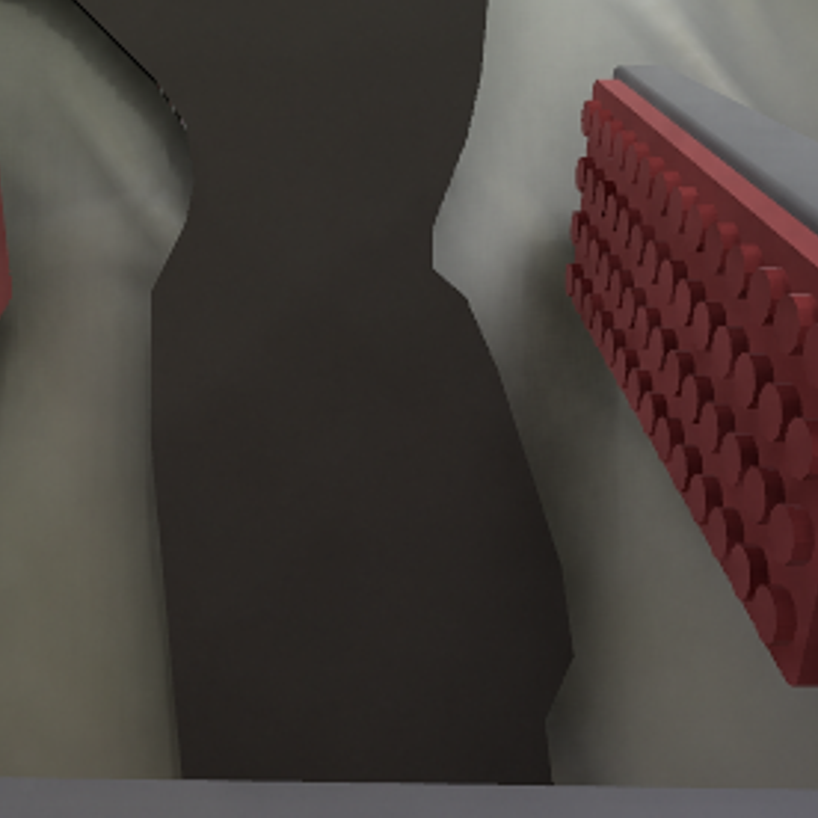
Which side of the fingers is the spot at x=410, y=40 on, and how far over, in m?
From here, 0.013 meters right.

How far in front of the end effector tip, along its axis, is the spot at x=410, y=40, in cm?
Still 1.5 centimeters.

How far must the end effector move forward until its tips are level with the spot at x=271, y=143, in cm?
About 0.7 centimeters, forward only.

